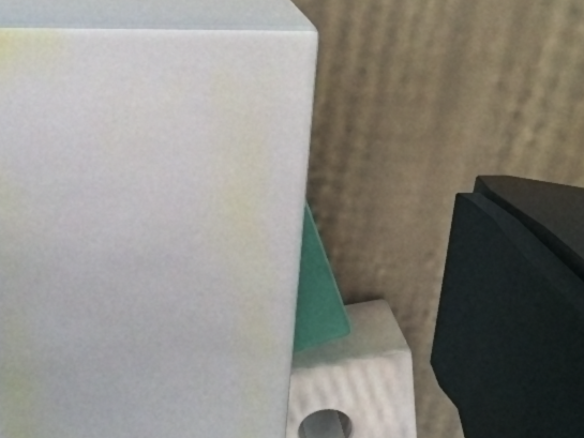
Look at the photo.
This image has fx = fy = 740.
Prompt: Is pixel (564, 148) left or right of the robot hand?
Response: right

Prompt: Would a 3 cm advance of the TCP along its approach vector fall short of pixel (564, 148)?
Response: yes

